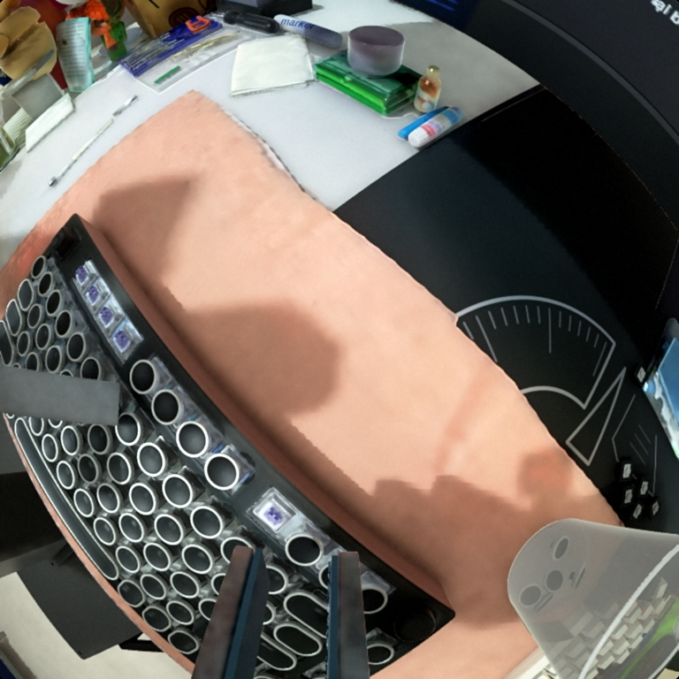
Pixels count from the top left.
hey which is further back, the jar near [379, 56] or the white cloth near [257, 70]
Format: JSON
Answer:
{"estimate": "white cloth"}
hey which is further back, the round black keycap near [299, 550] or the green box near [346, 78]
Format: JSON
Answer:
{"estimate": "green box"}
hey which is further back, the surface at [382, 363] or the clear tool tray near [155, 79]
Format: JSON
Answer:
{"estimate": "clear tool tray near [155, 79]"}
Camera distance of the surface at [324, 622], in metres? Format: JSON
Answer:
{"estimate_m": 0.113}
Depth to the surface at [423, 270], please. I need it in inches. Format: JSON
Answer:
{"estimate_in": 7.2}
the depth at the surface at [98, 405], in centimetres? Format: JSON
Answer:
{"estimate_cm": 11.5}
